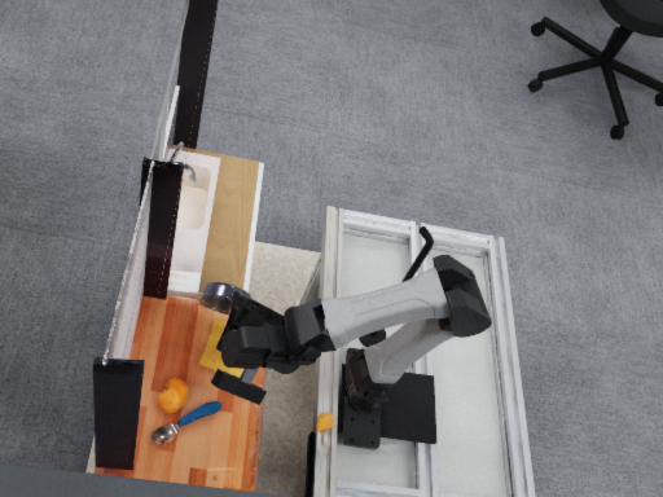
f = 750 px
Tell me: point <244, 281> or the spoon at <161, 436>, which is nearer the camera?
spoon at <161, 436>
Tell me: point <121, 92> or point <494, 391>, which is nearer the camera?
point <494, 391>
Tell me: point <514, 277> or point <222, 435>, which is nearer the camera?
point <222, 435>
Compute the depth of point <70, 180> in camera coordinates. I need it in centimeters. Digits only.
220
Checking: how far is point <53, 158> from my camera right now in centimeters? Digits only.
223
